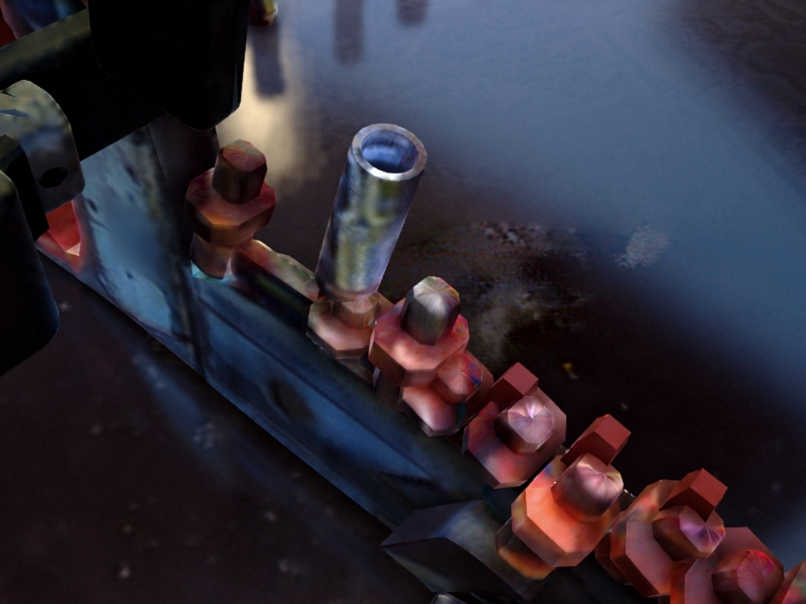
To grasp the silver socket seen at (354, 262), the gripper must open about 0.5 inches.
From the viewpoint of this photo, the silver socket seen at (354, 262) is 5.8 inches away.
